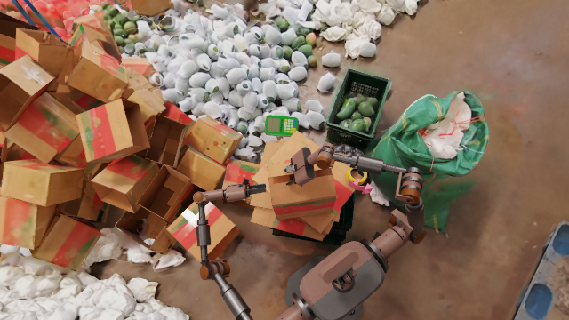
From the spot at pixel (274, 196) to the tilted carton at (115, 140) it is 1.07 meters.
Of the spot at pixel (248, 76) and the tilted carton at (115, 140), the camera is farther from the spot at pixel (248, 76).
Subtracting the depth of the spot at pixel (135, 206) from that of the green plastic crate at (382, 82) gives 0.45 meters.
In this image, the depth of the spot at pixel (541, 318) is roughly 2.17 meters.
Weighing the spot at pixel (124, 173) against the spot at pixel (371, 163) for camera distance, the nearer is the spot at pixel (371, 163).
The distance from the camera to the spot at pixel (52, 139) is 2.19 meters.
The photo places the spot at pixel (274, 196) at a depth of 1.60 meters.
